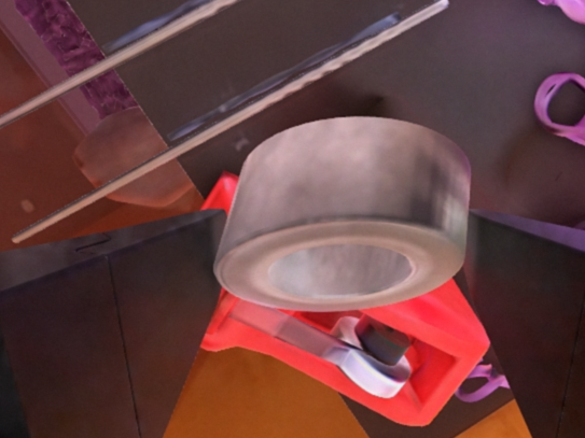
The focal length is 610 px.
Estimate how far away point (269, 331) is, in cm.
25.8
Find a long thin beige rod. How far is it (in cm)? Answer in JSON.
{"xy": [187, 142], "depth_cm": 27.6}
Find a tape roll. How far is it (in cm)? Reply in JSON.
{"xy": [350, 226], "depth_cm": 9.8}
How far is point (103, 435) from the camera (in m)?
0.075
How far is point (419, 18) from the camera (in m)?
0.287
